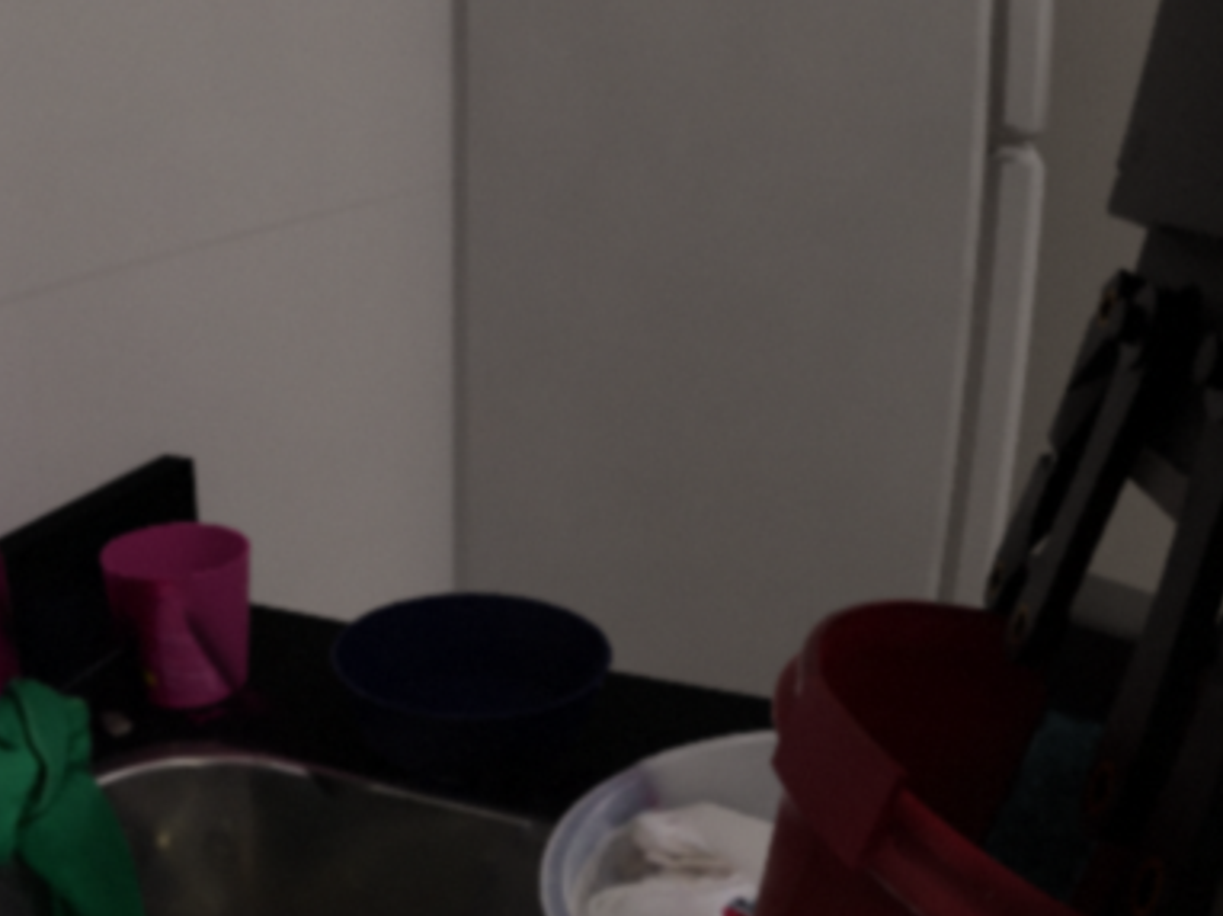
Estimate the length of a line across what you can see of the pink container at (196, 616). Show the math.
Actual size ≈ 8.6 cm
Edge pixels: (112, 614), (248, 614)
Size in the image = 248 - 112 = 136 px
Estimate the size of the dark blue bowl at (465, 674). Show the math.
Actual size ≈ 14.2 cm
Edge pixels: (343, 687), (601, 687)
Size in the image = 601 - 343 = 258 px
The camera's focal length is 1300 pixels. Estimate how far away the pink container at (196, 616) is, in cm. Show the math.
Depth = focal length × actual size / size in the image = 1300 × 8.6 / 136 = 82.2 cm
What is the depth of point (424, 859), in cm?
70.6
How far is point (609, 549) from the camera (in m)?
1.416
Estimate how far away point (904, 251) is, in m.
1.185
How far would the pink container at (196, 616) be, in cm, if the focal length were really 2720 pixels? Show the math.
Depth = focal length × actual size / size in the image = 2720 × 8.6 / 136 = 172.0 cm
